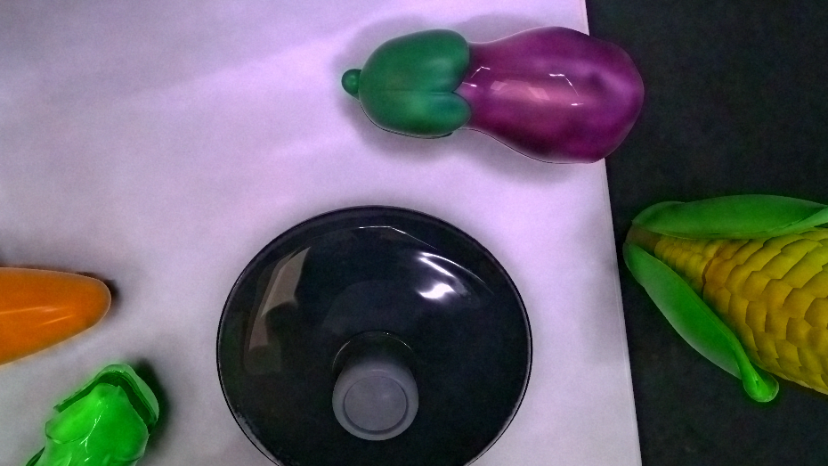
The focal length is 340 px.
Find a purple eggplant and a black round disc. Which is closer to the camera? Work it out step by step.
Purple eggplant: at (579, 111), depth ≈ 8.5 cm
Black round disc: at (341, 334), depth ≈ 11.9 cm
Compare the depths: 8.5 < 11.9
Closer to the camera: purple eggplant
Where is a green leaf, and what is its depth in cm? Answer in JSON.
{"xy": [681, 298], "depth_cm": 9.5}
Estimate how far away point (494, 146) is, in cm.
12.1
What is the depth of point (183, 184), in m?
0.12
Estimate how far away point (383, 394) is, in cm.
10.5
